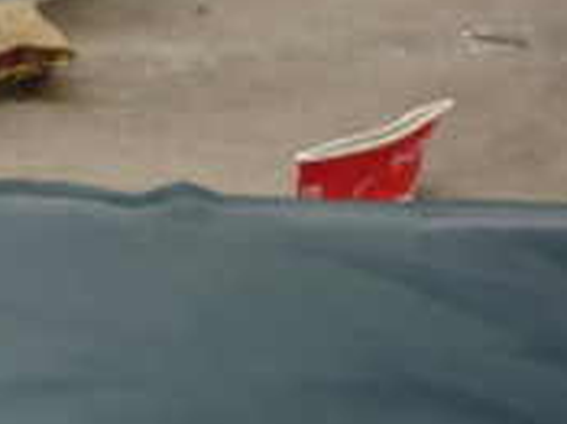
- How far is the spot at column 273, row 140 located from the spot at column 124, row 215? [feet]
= 2.4
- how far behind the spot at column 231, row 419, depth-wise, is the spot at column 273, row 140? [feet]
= 3.0
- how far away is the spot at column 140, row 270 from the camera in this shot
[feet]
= 8.1
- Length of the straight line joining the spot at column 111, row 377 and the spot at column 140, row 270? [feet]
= 0.4
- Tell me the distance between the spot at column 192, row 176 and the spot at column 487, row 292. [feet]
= 2.5
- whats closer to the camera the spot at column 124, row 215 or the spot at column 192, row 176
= spot at column 124, row 215
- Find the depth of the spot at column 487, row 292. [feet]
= 8.1
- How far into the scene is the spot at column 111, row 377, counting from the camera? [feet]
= 7.7
